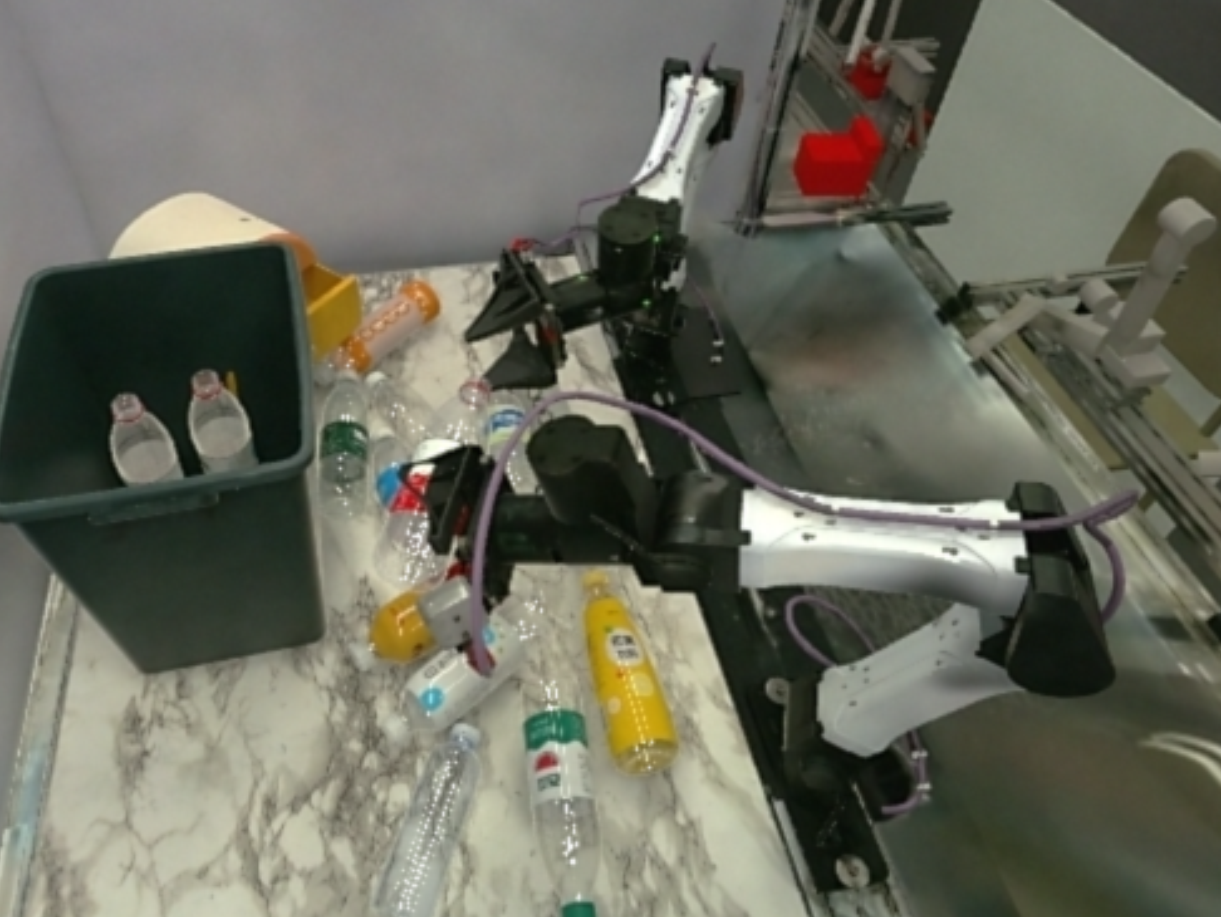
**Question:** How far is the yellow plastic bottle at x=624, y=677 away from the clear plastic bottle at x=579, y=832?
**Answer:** 15.6cm

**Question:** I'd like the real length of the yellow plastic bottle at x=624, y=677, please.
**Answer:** 21.2cm

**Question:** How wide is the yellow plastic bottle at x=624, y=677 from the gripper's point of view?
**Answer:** 6.5cm

